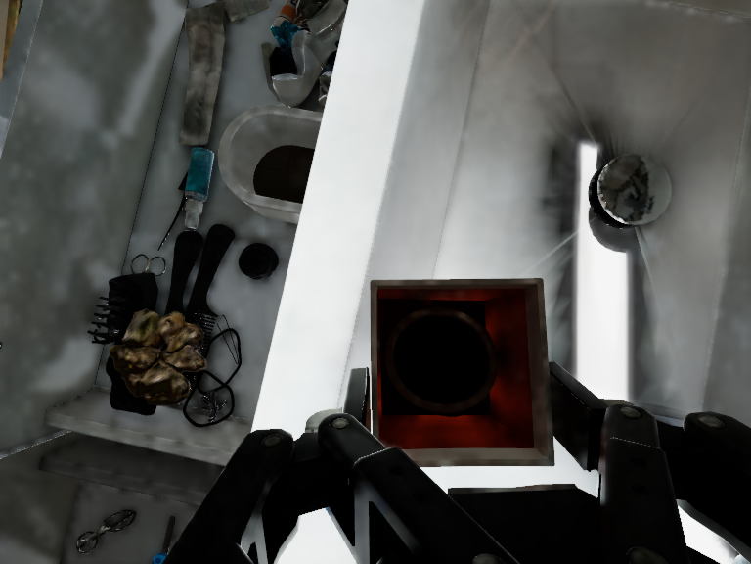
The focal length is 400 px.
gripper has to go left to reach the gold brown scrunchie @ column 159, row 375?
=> Yep
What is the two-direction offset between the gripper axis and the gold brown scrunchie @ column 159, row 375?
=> Move the gripper 27.5 cm left and 13.0 cm down.
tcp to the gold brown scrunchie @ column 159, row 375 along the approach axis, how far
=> Still 27.5 cm.
